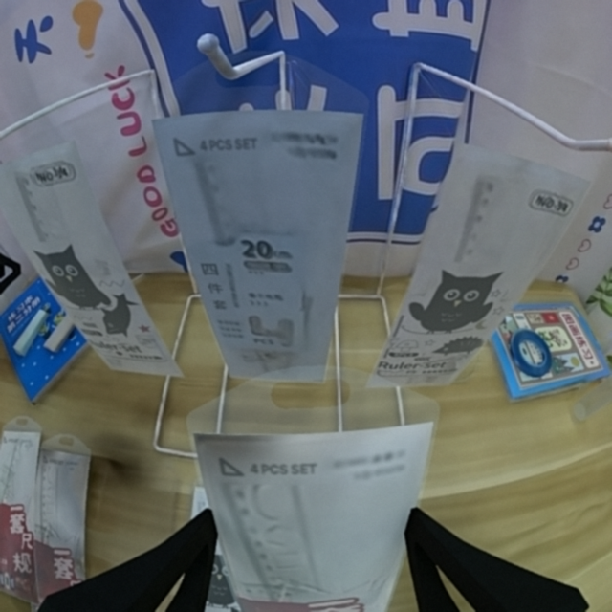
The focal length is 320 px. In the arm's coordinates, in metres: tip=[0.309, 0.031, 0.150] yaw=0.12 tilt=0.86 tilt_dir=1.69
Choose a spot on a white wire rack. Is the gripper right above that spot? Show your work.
White wire rack: pixel (495, 98)
Going straight down, the gripper lands at: (306, 521)
Gap right in the image: about 0.088 m
Gap up in the image: about 0.148 m
Image right, in the arm's axes = (cos(yaw), sin(yaw)) = (cos(0.12), sin(0.12)) = (0.993, 0.120)
Image up, in the arm's axes = (-sin(yaw), cos(yaw)) = (-0.120, 0.993)
Move = gap right * image right + gap up * image up = 0.088 * (0.993, 0.120) + 0.148 * (-0.120, 0.993) = (0.070, 0.158) m
Goal = tip + move = (0.309, 0.031) + (0.070, 0.158) = (0.379, 0.189) m
Distance to move = sqrt(0.070^2 + 0.158^2) = 0.173 m
Lined up (within 0.02 m)? 0.173 >= 0.02, so no
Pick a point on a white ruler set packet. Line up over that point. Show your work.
White ruler set packet: pixel (94, 270)
Going straight down, the gripper lands at: (306, 521)
Gap right in the image: about -0.128 m
Gap up in the image: about 0.116 m
Image right, in the arm's axes = (cos(yaw), sin(yaw)) = (cos(0.12), sin(0.12)) = (0.993, 0.120)
Image up, in the arm's axes = (-sin(yaw), cos(yaw)) = (-0.120, 0.993)
Move = gap right * image right + gap up * image up = -0.128 * (0.993, 0.120) + 0.116 * (-0.120, 0.993) = (-0.141, 0.100) m
Goal = tip + move = (0.309, 0.031) + (-0.141, 0.100) = (0.168, 0.131) m
Distance to move = sqrt((-0.141)^2 + 0.100^2) = 0.173 m
Lined up before the move (within 0.02 m)? 0.173 >= 0.02, so no
